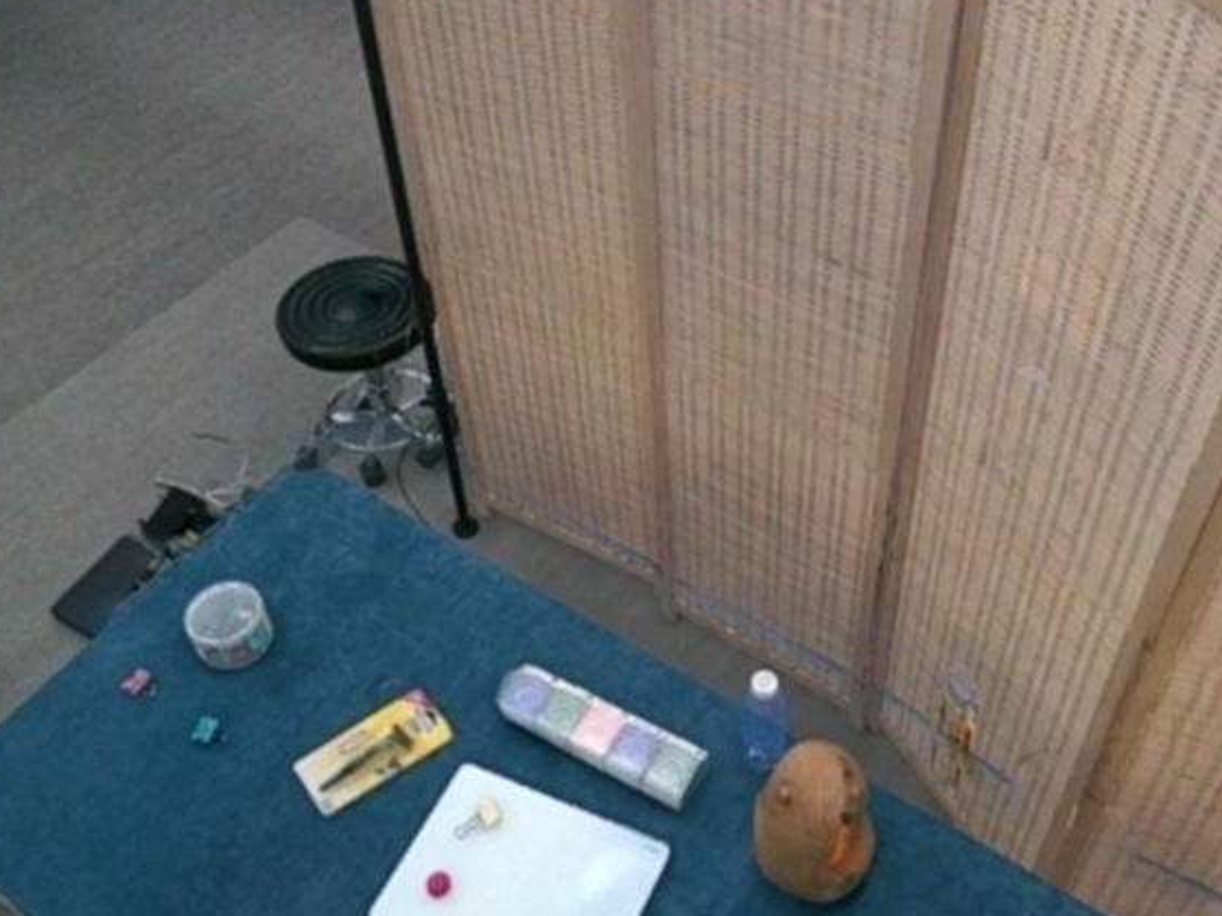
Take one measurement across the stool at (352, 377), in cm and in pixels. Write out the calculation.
Physical size ≈ 51.1 cm
Edges: (329, 262), (374, 487)
Size in pixels = √((374 − 329)² + (487 − 262)²) = 229 px
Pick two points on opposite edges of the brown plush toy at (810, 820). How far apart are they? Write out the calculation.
Physical size ≈ 13.9 cm
Edges: (754, 820), (870, 820)
Size in pixels = 870 − 754 = 116 px
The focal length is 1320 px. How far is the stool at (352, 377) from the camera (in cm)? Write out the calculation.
Depth = focal length × physical size ÷ size in pixels = 1320 × 51.1 ÷ 229 = 294.6 cm
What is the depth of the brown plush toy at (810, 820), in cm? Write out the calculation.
Depth = focal length × physical size ÷ size in pixels = 1320 × 13.9 ÷ 116 = 158.2 cm
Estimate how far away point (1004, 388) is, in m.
1.72
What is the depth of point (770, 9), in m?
1.62
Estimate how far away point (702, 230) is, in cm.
194.7
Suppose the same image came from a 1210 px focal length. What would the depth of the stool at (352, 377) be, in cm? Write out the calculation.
Depth = focal length × physical size ÷ size in pixels = 1210 × 51.1 ÷ 229 = 270.0 cm
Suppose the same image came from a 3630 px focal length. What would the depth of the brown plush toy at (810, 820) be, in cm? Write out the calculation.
Depth = focal length × physical size ÷ size in pixels = 3630 × 13.9 ÷ 116 = 435.0 cm
